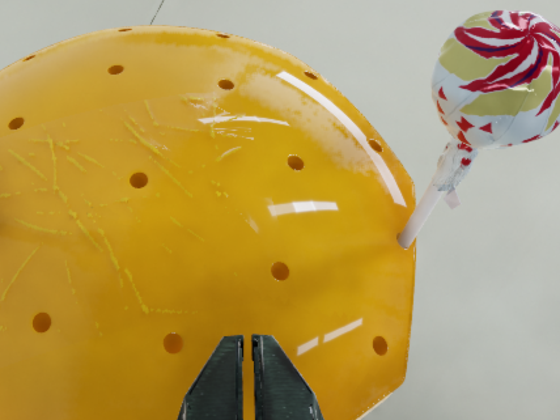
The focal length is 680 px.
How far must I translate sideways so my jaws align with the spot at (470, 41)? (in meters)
0.038 metres to the right

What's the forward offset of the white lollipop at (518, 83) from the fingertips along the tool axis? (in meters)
0.028 metres

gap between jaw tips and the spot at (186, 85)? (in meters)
0.084 metres

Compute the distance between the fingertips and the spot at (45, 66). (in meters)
0.112 metres

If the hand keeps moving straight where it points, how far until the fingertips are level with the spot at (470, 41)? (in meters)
0.035 metres

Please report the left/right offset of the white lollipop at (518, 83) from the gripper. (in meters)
0.045 metres to the right

